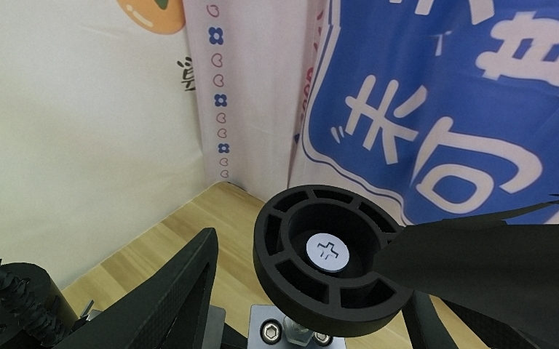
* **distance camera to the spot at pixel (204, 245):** 8.8 cm
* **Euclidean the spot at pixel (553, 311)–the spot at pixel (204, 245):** 8.9 cm
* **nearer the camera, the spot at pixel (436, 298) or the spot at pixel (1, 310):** the spot at pixel (1, 310)
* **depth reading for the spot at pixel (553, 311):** 1.2 cm
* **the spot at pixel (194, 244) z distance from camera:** 8.8 cm
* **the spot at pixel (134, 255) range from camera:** 50.3 cm
